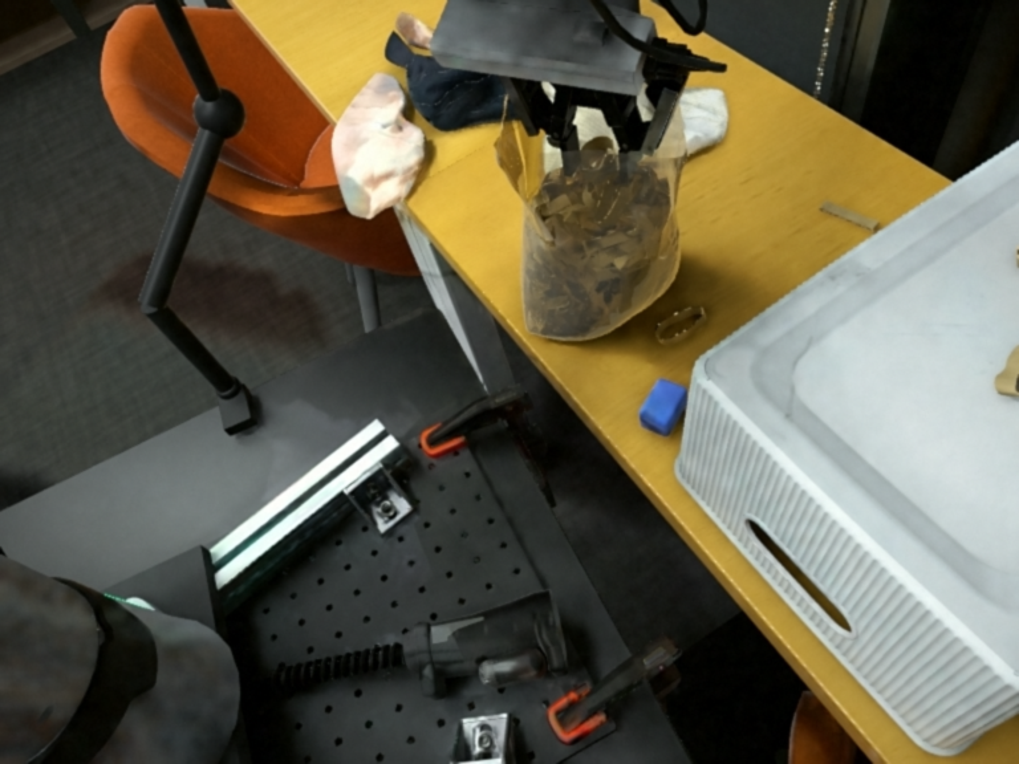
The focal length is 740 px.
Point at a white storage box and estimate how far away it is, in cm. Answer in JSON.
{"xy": [894, 385], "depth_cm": 48.6}
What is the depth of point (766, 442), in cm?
47.7
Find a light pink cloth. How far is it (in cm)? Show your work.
Location: (368, 142)
Endpoints: (334, 164), (415, 126)
Span in pixels = √((415 - 334)² + (164 - 126)²) = 89 px
Real span ≈ 11.7 cm
Distance from the camera = focal length × real span / span in pixels = 740 × 11.7 / 89 = 97.3 cm
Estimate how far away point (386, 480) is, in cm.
65.8
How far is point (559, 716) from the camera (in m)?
0.537
